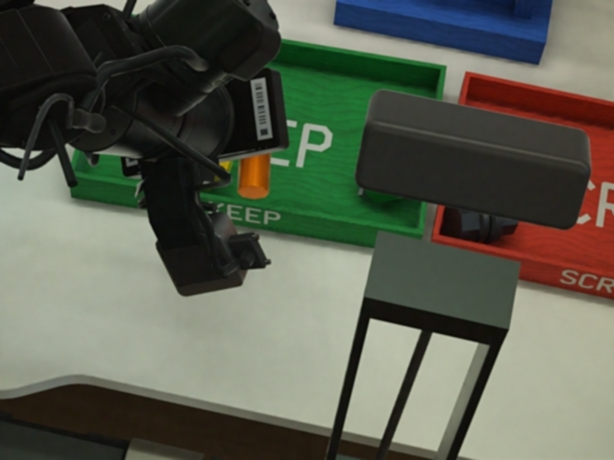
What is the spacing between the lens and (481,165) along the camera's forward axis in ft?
2.11

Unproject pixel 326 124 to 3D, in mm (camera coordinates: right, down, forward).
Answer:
(14, -77, 1143)

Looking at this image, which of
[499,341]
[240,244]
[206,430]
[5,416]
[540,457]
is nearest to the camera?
[499,341]

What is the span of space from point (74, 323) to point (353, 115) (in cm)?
25.8

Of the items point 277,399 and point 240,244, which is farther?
point 277,399

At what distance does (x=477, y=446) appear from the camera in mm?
1035

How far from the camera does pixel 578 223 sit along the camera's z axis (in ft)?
3.66

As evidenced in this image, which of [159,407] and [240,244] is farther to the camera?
[159,407]

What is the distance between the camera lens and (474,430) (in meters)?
1.04

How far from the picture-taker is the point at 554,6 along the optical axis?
47.77 inches

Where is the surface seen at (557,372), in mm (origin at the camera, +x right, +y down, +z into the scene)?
(172, 97, 1064)

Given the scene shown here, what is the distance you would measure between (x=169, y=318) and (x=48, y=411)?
80.7cm

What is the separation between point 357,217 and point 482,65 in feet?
0.56

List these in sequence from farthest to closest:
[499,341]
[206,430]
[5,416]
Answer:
[206,430], [5,416], [499,341]

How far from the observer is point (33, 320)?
1061 millimetres

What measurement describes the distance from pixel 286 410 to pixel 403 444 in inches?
3.17

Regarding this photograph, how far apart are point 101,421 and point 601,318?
2.897ft

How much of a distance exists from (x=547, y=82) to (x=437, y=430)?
11.77 inches

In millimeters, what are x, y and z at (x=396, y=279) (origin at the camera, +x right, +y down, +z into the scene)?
(37, 21, 652)

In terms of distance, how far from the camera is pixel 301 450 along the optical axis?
1.82m

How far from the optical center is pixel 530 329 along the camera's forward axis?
1.08 m

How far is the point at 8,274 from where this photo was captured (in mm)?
1077

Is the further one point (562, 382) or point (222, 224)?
point (562, 382)
